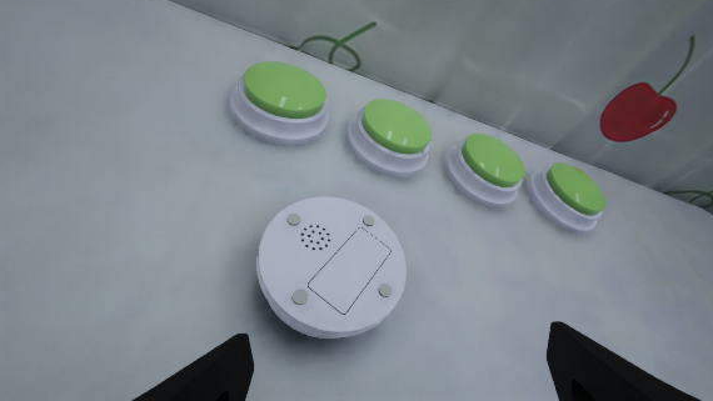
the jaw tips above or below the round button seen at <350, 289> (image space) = Below.
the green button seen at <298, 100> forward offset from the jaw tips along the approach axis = 8.5 inches.
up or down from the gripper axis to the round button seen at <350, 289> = Down.
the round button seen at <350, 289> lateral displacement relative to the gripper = Left 1.0 inches.
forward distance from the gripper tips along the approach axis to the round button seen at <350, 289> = 3.2 inches.
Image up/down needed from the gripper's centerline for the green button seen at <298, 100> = Up.
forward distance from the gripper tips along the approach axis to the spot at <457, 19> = 13.5 inches.
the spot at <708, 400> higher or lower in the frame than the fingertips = Lower.
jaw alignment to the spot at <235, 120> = Left 5.5 inches, up 1.1 inches.
